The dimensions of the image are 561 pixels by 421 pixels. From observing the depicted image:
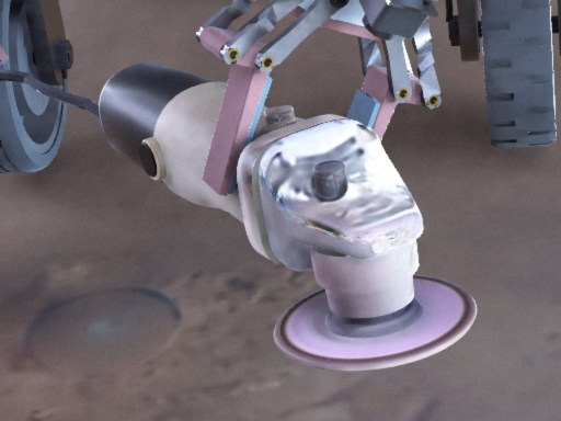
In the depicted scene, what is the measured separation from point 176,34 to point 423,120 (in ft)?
0.93

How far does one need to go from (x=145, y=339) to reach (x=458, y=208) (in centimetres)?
23.8

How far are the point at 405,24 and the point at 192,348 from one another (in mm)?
350

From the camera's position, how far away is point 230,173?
32.40 inches

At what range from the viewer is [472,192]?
1197mm

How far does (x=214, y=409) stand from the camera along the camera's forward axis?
101.6cm

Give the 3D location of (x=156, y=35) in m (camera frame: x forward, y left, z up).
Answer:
(1.493, 0.106, 0.149)

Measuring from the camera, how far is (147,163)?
90.5cm

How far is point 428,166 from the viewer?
123.7cm

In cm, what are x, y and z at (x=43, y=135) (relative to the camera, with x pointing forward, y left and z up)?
(129.3, 17.5, 5.5)

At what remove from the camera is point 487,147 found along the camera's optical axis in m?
1.25

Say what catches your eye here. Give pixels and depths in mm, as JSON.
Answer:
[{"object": "dark grinder power cord", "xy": [22, 77], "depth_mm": 1103}, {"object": "angle grinder", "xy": [302, 203], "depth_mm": 784}]

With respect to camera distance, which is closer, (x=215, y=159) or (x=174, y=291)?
(x=215, y=159)

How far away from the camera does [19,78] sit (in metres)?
1.10

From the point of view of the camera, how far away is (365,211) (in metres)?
0.78

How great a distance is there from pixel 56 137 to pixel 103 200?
0.262 ft

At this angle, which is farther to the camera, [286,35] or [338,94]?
[338,94]

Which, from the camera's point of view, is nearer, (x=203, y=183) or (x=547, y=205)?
(x=203, y=183)
